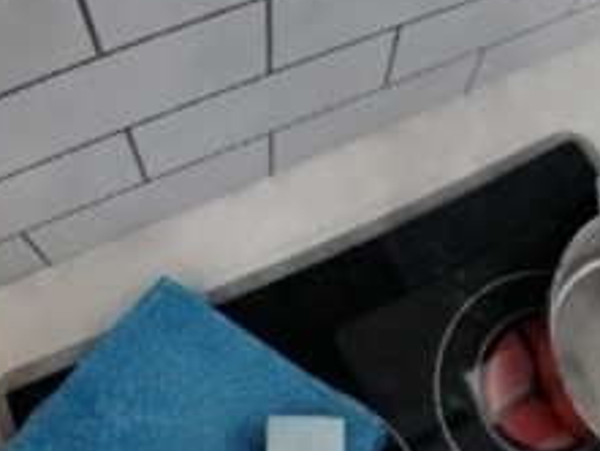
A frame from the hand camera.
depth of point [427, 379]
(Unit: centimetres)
23.9 cm

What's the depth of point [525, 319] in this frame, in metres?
0.249 m

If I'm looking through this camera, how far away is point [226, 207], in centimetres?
26.8 cm

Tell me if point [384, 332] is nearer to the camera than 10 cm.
No

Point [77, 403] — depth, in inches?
8.7 in

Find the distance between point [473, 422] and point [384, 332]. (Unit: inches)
1.9 in

